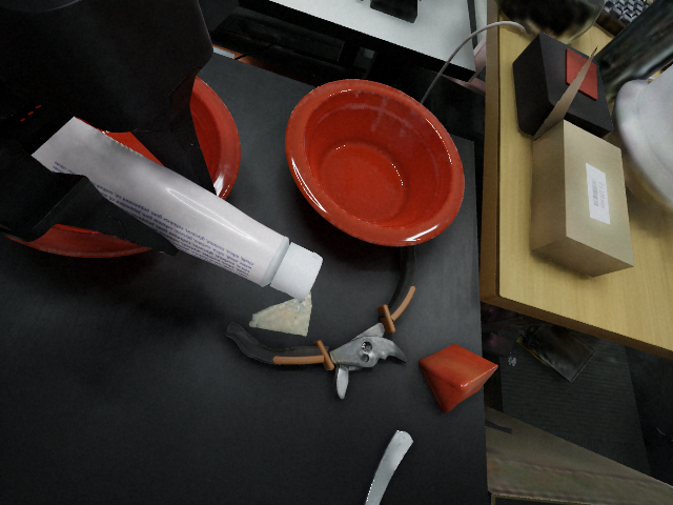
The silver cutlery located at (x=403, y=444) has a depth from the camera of 26cm.
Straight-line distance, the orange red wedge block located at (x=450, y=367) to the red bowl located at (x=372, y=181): 19cm.
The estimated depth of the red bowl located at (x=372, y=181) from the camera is 35cm.
